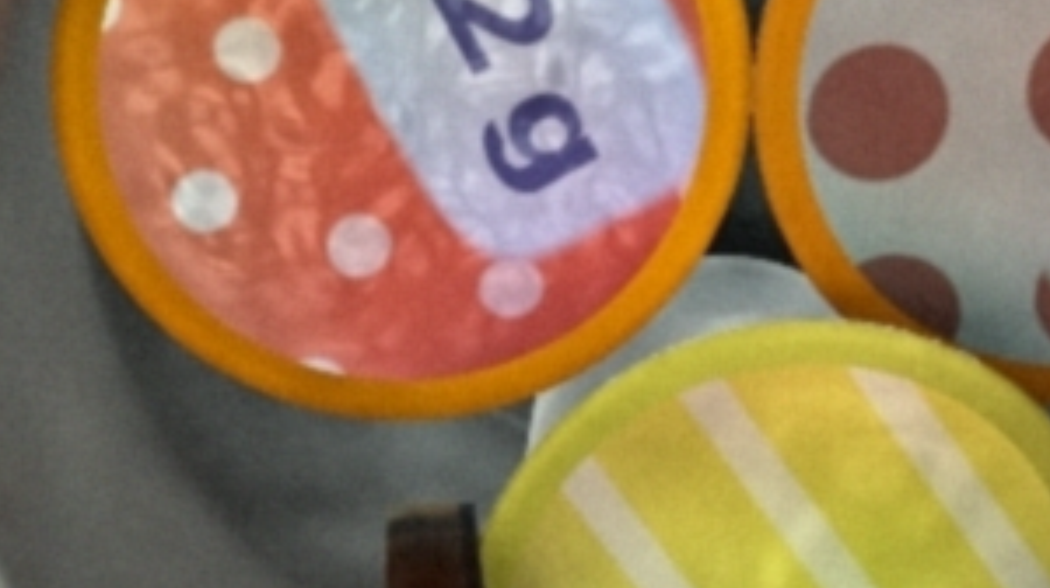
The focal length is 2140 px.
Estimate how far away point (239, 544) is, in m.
0.20
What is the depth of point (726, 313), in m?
0.17
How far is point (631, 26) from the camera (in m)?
0.15
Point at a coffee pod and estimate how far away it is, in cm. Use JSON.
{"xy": [502, 89], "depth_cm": 15.5}
